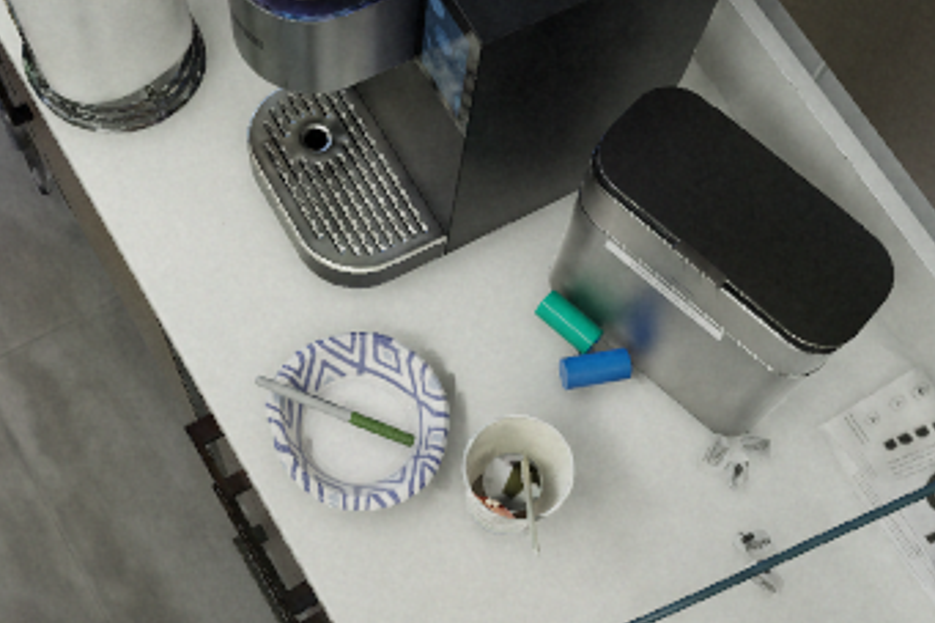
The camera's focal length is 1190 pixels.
> Now determine: the gray bin located at 675,262 or the patterned paper bowl, which is farther from the camera?
patterned paper bowl
> Estimate the distance that separates the patterned paper bowl located at 349,374 and the gray bin located at 675,262. Report lengths in centimeters. Digits only.
31.7
> Before I do anything, I need to know how wide the gray bin located at 675,262 is. Report lengths in centimeters. Digits only.
23.4
